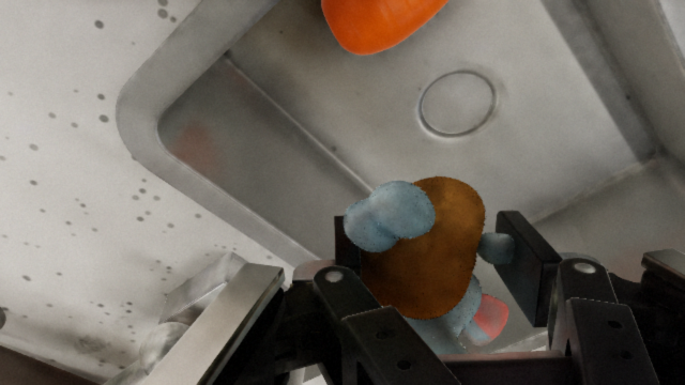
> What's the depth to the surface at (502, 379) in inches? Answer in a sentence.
Seen from the camera, the surface at (502, 379) lies at a depth of 3.6 inches.
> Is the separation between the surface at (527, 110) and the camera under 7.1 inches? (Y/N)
N.
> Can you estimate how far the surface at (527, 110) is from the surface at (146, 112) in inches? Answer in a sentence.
The segment joining the surface at (146, 112) and the surface at (527, 110) has a length of 7.3 inches.
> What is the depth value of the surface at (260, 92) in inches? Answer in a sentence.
From where the picture was taken, the surface at (260, 92) is about 9.6 inches away.
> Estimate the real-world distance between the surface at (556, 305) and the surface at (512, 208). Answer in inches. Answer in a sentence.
The 3D distance between the surface at (556, 305) and the surface at (512, 208) comes to 7.2 inches.
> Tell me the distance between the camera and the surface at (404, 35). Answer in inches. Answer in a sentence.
The range from the camera to the surface at (404, 35) is 7.9 inches.
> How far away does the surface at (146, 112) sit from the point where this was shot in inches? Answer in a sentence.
From the lens, the surface at (146, 112) is about 6.8 inches away.
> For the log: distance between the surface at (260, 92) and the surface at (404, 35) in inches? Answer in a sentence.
Measured in 3D, the distance from the surface at (260, 92) to the surface at (404, 35) is 3.2 inches.
